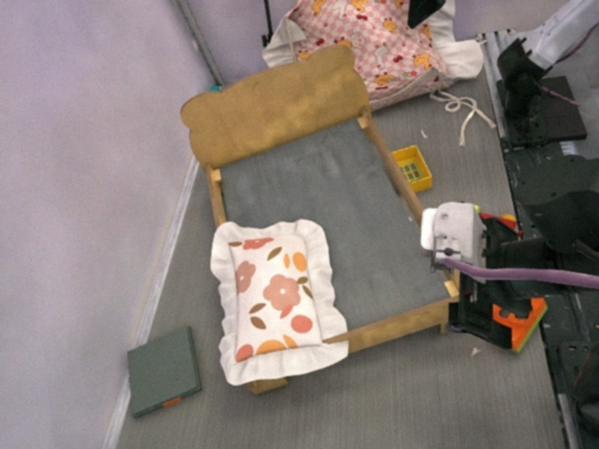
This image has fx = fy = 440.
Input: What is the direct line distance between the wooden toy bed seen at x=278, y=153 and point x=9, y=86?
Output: About 19.5 in, straight-line.
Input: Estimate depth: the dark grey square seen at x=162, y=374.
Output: I'd say 31.8 in.
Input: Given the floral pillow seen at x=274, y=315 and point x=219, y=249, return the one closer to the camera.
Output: Going with the floral pillow seen at x=274, y=315.
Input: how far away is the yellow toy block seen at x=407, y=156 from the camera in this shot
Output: It's 38.1 in away.
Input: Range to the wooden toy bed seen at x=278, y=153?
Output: Depth: 38.1 in.
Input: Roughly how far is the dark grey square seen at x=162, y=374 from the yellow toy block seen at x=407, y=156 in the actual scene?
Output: Close to 26.1 in.
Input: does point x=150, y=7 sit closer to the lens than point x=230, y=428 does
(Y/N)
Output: N
